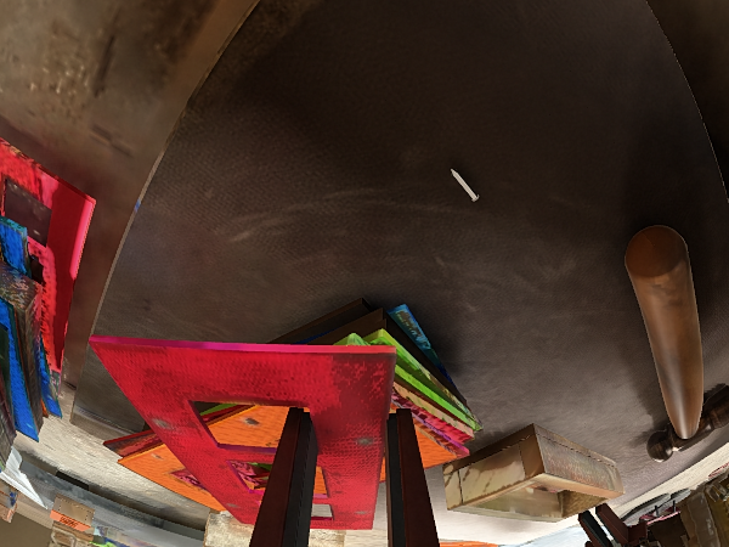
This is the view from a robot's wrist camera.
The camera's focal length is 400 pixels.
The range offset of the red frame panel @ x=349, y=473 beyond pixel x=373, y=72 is 0.036 m.
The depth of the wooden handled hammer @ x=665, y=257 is 0.116 m.
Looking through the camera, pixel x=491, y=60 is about 0.099 m away.
